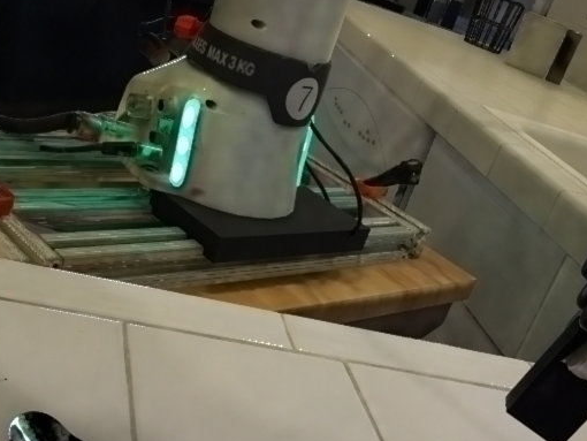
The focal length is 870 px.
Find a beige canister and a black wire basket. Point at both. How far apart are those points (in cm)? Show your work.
Beige canister: at (534, 39), depth ≈ 191.1 cm
Black wire basket: at (472, 42), depth ≈ 210.4 cm
Offset across the image ≈ 10.8 cm
Depth offset = 210.4 - 191.1 = 19.3 cm
Straight-line distance = √(offset across the image² + depth offset²) = √(10.8² + 19.3²) = 22.1 cm
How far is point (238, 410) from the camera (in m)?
0.365
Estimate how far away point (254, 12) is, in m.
0.708
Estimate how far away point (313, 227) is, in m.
0.802
